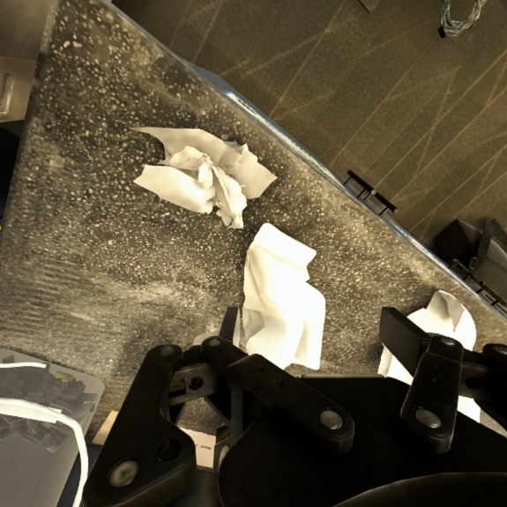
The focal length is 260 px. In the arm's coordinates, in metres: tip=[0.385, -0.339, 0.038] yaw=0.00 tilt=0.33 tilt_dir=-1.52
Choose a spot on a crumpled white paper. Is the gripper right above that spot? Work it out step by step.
Crumpled white paper: at (281, 336)
Going straight down, the gripper lands at: (287, 238)
Gap right in the picture ≈ -0.006 m
Gap up in the picture ≈ -0.082 m
Picture right, in the arm's axes = (cos(yaw), sin(yaw)) = (cos(0.00), sin(0.00)) = (1.000, 0.000)
Picture up, in the arm's axes = (-sin(yaw), cos(yaw)) = (0.000, 1.000)
Move = gap right × picture right + gap up × picture up = -0.006 × (1.000, 0.000) + (-0.082) × (0.000, 1.000) = (-0.006, -0.082) m
New position = tip + move = (0.385, -0.339) + (-0.006, -0.082) = (0.379, -0.421) m
Length of the move = √((-0.006)² + (-0.082)²) = 0.082 m
Lined up (within 0.02 m)? 0.082 ≥ 0.02, so no
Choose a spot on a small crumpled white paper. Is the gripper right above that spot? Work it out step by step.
Small crumpled white paper: at (204, 185)
Going straight down, the gripper lands at: (287, 238)
Gap right in the picture ≈ -0.067 m
Gap up in the picture ≈ 0.067 m
Picture right, in the arm's axes = (cos(yaw), sin(yaw)) = (cos(0.00), sin(0.00)) = (1.000, 0.000)
Picture up, in the arm's axes = (-sin(yaw), cos(yaw)) = (0.000, 1.000)
Move = gap right × picture right + gap up × picture up = -0.067 × (1.000, 0.000) + 0.067 × (0.000, 1.000) = (-0.067, 0.067) m
New position = tip + move = (0.385, -0.339) + (-0.067, 0.067) = (0.318, -0.272) m
Length of the move = √((-0.067)² + 0.067²) = 0.095 m
Lined up (within 0.02 m)? 0.095 ≥ 0.02, so no
